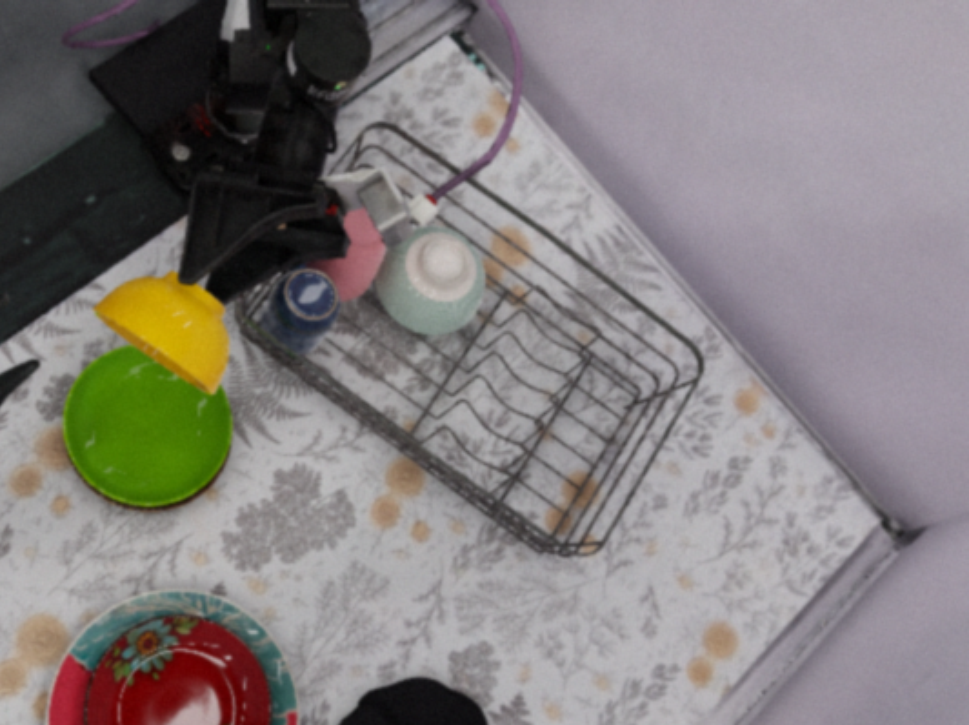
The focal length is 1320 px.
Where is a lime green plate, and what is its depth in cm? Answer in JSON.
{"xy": [182, 446], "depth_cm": 121.8}
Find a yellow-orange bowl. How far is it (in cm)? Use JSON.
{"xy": [186, 344], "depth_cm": 96.1}
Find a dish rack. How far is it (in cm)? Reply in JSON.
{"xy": [380, 420], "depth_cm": 116.9}
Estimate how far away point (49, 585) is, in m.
1.161
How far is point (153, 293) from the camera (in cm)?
96.8
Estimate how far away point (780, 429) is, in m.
1.409
